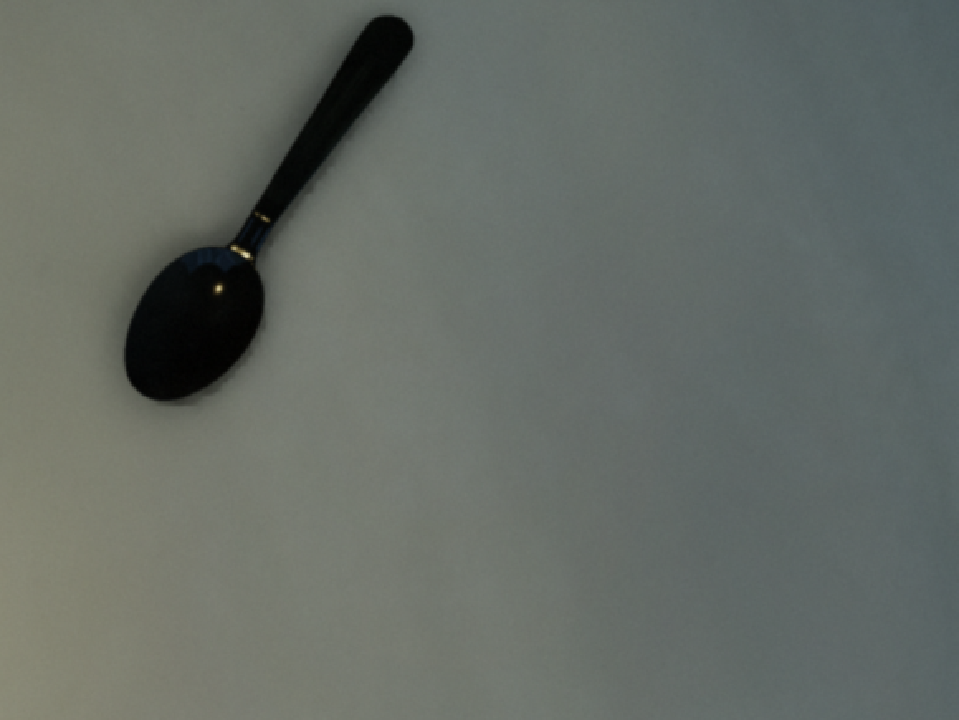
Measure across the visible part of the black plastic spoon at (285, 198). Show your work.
Real span ~ 15.4 cm
Edge pixels: (140, 393), (411, 31)
Apparent span = sqrt((411 - 140)**2 + (393 - 31)**2) = 452 px
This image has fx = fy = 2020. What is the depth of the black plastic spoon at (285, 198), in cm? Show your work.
Depth = focal length * real span / apparent span = 2020 * 15.4 / 452 = 68.8 cm
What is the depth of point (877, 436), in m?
0.669
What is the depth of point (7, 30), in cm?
66.0
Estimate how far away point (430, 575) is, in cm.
63.6
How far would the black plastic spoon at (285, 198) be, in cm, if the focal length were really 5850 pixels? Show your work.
Depth = focal length * real span / apparent span = 5850 * 15.4 / 452 = 199.3 cm
